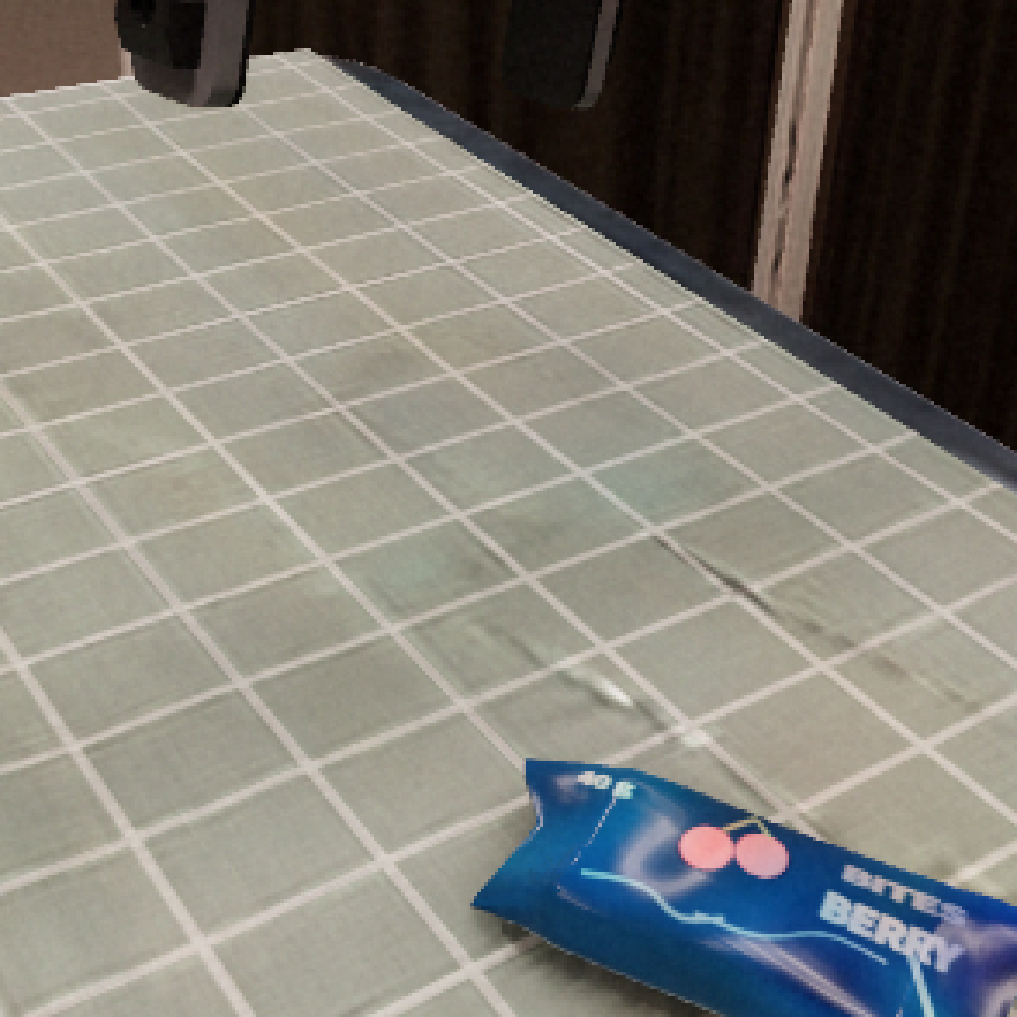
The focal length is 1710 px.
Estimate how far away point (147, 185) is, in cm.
75.0
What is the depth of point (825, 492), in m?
0.56
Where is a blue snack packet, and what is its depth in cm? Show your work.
Location: (939, 963)
Edge pixels: (526, 839), (1009, 1014)
Size in the image = √((1009 − 526)² + (1014 − 839)²) = 514 px
Physical size ≈ 11.1 cm
Depth = focal length × physical size ÷ size in the image = 1710 × 11.1 ÷ 514 = 36.9 cm
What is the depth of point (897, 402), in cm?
61.7
